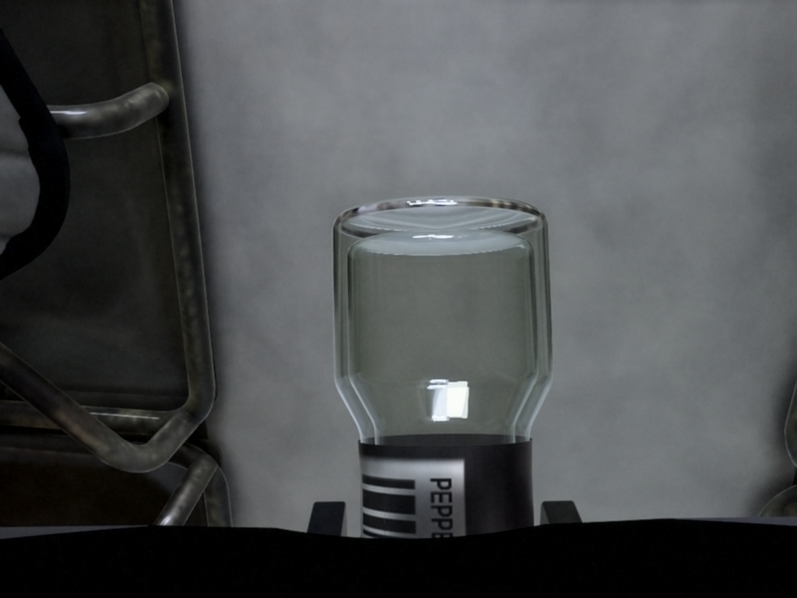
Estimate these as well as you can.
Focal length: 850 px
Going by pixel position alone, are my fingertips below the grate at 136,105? Yes
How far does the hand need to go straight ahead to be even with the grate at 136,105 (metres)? Around 0.033 m
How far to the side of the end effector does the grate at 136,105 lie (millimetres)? Left: 73 mm
